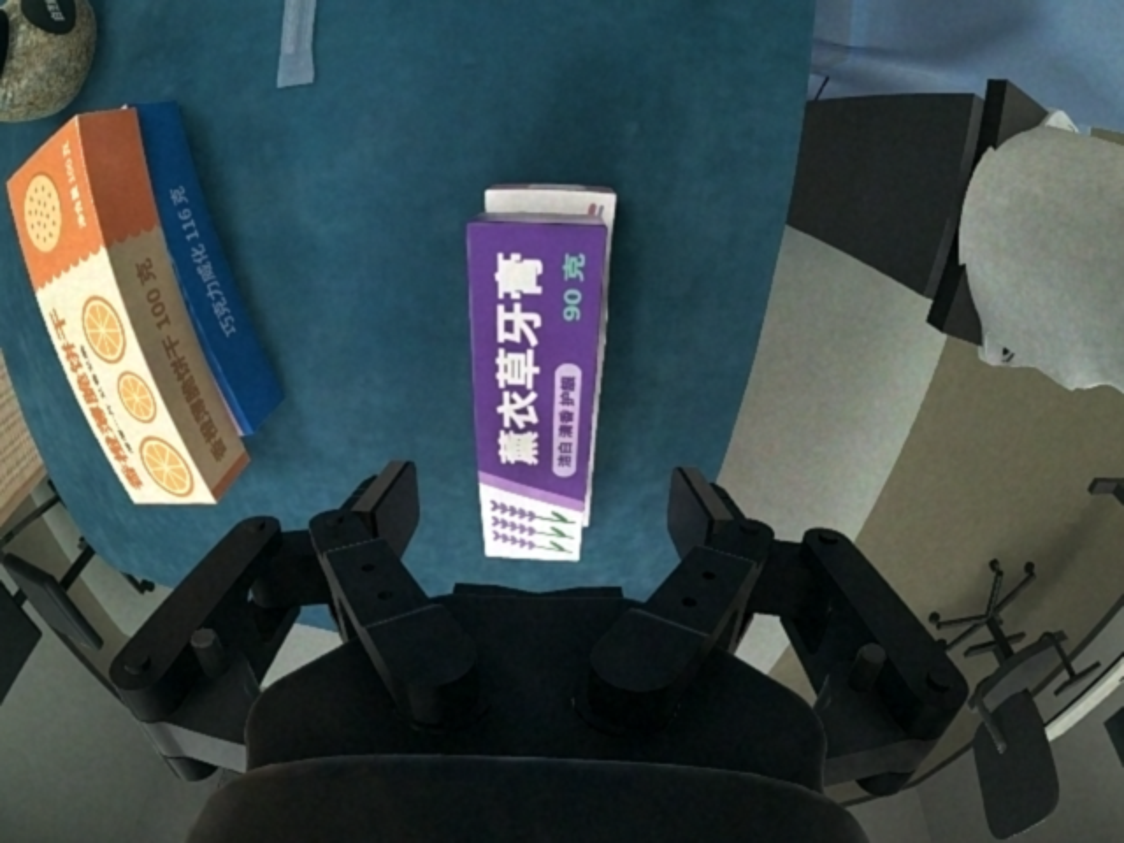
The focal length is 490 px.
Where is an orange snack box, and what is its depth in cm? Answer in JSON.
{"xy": [146, 422], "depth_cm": 20.3}
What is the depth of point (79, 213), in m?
0.14
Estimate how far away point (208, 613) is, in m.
0.07
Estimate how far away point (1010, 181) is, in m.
0.17
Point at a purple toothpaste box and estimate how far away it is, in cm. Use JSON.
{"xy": [527, 501], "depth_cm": 25.2}
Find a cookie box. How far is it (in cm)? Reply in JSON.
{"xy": [222, 308], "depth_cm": 23.9}
